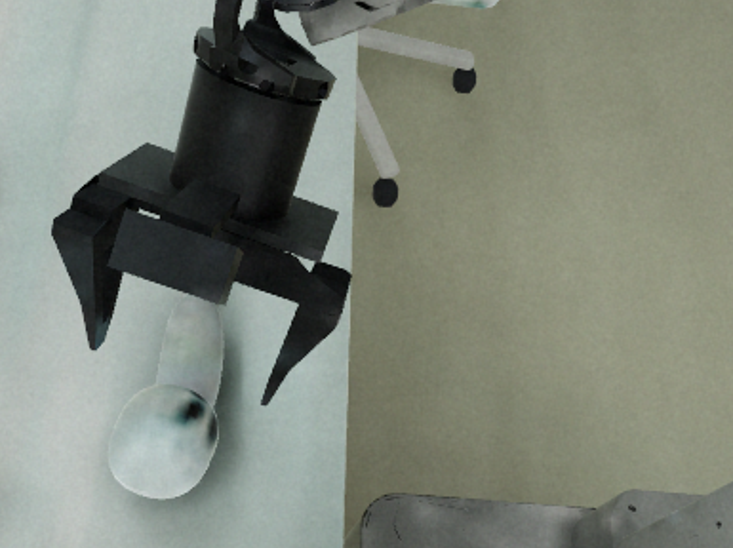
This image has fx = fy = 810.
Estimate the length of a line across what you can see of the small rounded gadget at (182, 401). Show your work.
Real span ~ 11.5 cm
Edge pixels: (137, 494), (222, 323)
Span in pixels = sqrt((222 - 137)**2 + (494 - 323)**2) = 191 px
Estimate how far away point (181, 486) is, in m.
0.43
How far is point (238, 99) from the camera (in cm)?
33.6
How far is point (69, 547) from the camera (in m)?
0.44
